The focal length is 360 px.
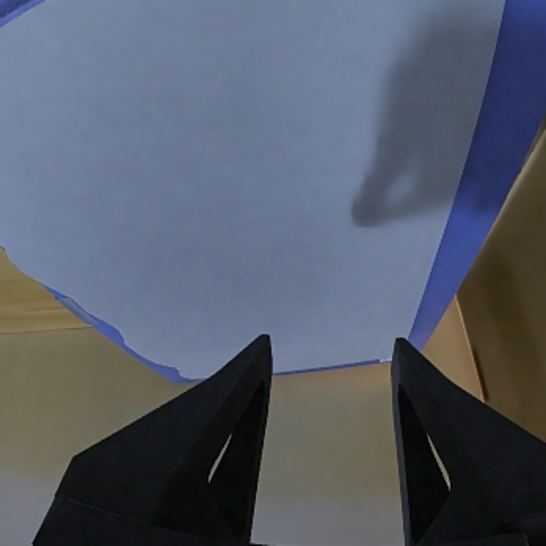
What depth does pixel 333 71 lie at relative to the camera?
8.6 cm

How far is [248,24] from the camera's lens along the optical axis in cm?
7.5

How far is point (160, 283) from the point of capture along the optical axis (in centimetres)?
17.5

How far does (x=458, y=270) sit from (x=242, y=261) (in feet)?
0.380

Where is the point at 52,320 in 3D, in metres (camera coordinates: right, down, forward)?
(-0.254, 0.051, 0.365)

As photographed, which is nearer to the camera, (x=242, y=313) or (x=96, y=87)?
(x=96, y=87)

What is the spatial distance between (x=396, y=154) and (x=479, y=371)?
0.782 ft

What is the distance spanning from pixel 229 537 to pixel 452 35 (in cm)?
13.6

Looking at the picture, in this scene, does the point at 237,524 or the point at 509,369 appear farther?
the point at 509,369

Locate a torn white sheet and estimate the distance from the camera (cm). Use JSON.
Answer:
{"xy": [143, 168], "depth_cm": 11.4}

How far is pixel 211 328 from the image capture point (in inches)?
8.77

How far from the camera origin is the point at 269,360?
4.47 inches

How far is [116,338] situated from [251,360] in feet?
0.597

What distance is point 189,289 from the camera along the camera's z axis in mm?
181

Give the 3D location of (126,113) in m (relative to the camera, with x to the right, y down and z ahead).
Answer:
(-0.044, -0.046, 0.095)

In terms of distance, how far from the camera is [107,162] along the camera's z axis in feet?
0.360

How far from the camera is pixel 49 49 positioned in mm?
73

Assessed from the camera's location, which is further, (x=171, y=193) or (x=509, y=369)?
(x=509, y=369)
